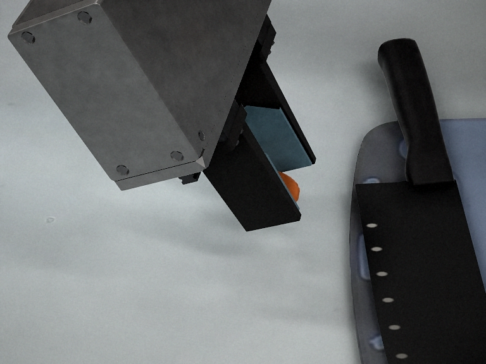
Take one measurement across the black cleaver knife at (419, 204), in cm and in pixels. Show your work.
True size ≈ 5.6 cm
Endpoints: (360, 214), (460, 198)
Apparent size = √((460 - 360)² + (214 - 198)²) = 101 px
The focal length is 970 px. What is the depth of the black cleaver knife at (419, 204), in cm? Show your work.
Depth = focal length · true size / apparent size = 970 · 5.6 / 101 = 53.8 cm
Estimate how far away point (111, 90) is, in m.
0.37
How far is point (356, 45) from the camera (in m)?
0.67
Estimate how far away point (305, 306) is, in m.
0.49
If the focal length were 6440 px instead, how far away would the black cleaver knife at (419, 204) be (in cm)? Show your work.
Depth = focal length · true size / apparent size = 6440 · 5.6 / 101 = 357.1 cm
